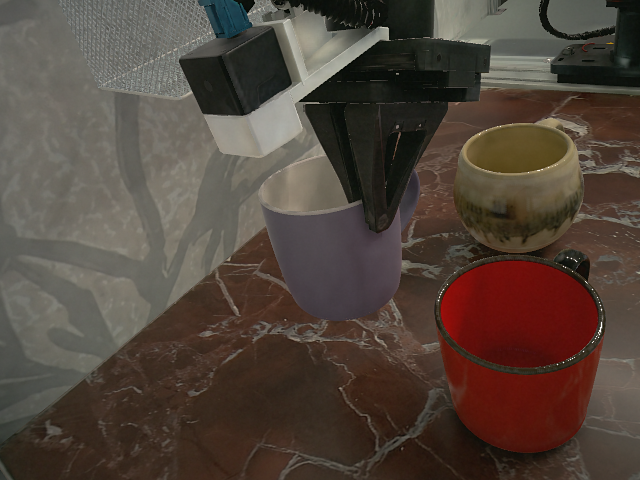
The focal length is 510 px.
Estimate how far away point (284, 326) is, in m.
0.441
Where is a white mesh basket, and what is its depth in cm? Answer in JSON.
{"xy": [103, 87], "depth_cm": 43.5}
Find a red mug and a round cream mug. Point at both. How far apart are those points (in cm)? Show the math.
Red mug: pixel (530, 328), depth ≈ 34.4 cm
Round cream mug: pixel (527, 202), depth ≈ 38.6 cm
Gap across the image ≈ 9.0 cm
Depth gap = 38.6 - 34.4 = 4.2 cm
Straight-line distance = √(gap across the image² + depth gap²) = √(9.0² + 4.2²) = 9.9 cm
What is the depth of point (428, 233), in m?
0.494
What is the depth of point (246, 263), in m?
0.527
